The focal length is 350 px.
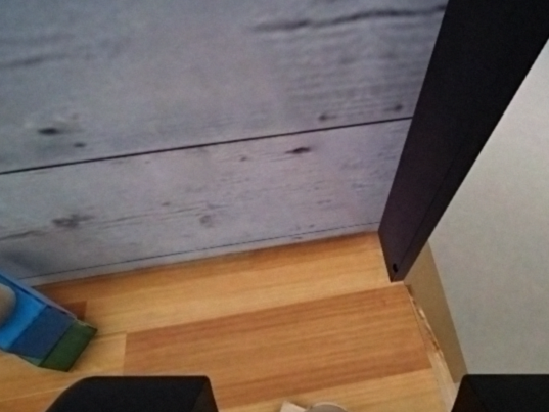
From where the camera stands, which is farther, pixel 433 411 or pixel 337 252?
pixel 337 252

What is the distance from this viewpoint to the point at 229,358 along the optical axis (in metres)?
0.235

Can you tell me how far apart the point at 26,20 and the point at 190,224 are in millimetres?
134

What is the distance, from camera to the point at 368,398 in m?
0.210

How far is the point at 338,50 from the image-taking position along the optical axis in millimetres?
137

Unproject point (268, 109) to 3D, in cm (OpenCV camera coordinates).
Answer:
(-0.2, -4.3, 16.0)

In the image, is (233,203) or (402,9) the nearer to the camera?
(402,9)

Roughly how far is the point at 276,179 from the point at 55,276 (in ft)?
0.620

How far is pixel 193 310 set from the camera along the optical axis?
0.256m

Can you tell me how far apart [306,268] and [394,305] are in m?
0.070

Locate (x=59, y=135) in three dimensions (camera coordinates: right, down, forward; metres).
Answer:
(-0.091, -0.030, 0.162)

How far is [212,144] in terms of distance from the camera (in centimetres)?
17.5

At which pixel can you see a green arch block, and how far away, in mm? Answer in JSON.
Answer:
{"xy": [83, 331], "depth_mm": 243}

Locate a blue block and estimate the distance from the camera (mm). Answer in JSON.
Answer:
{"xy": [32, 337], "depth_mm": 209}

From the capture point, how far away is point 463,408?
45 mm

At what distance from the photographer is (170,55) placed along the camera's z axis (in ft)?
0.443

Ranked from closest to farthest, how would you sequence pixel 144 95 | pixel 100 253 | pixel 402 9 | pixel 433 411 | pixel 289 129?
pixel 402 9, pixel 144 95, pixel 289 129, pixel 433 411, pixel 100 253

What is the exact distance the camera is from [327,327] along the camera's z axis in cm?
23.6

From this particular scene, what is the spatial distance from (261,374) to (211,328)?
0.048m
